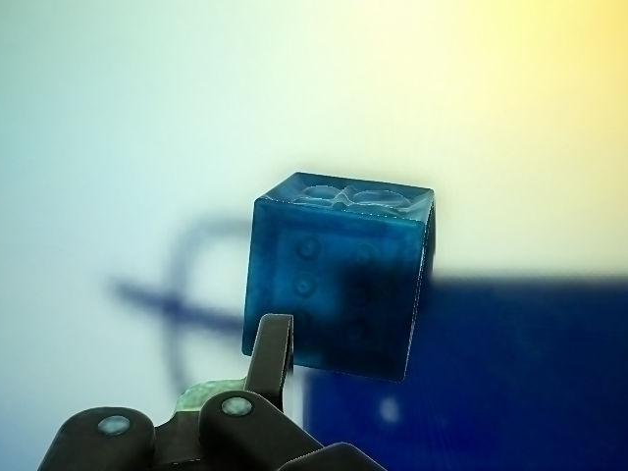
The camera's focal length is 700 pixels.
<question>Compute the norm of the vector from the blue block at x=346, y=311 to the surface at x=408, y=453.</question>
<answer>Approximately 9.8 centimeters.</answer>
<question>Need to know the nearer one: the surface at x=453, y=220 or the blue block at x=346, y=311.</question>
<answer>The blue block at x=346, y=311.</answer>
<question>Need the closer of the surface at x=188, y=268 and the surface at x=514, y=0 to the camera.</question>
<answer>The surface at x=514, y=0.</answer>
<question>In this picture, how far from the camera is the surface at x=154, y=21?</question>
<answer>Approximately 26.9 centimeters.</answer>
<question>Check whether the distance from the camera to the surface at x=581, y=76 is below 50 centimeters.</question>
<answer>Yes.</answer>
<question>What's the distance to the surface at x=147, y=397 from the camera position?</question>
<answer>Approximately 31.3 centimeters.</answer>
<question>Tell me if the surface at x=408, y=453 is beyond 50 centimeters from the camera.</question>
<answer>No.</answer>
<question>The surface at x=514, y=0 and the surface at x=154, y=21: distance?</question>
<answer>Approximately 13.3 centimeters.</answer>
